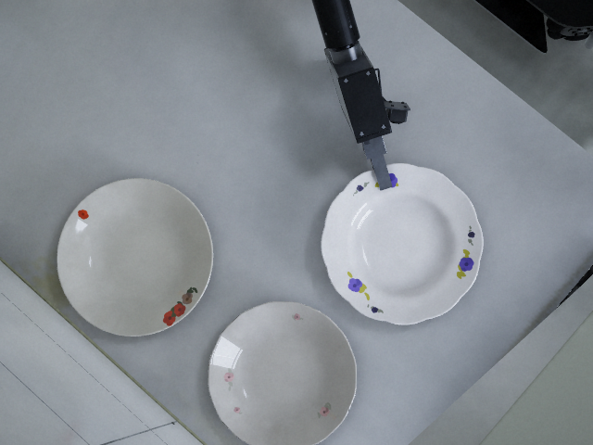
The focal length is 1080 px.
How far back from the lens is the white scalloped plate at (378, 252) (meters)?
~1.38 meters
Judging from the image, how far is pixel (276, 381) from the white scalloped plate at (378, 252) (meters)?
~0.21 meters
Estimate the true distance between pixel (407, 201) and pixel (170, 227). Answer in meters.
~0.31 meters
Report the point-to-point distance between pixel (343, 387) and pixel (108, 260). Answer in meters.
~0.35 meters
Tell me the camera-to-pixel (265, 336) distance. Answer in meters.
~1.38 meters
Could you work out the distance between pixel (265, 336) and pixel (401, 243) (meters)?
~0.21 meters
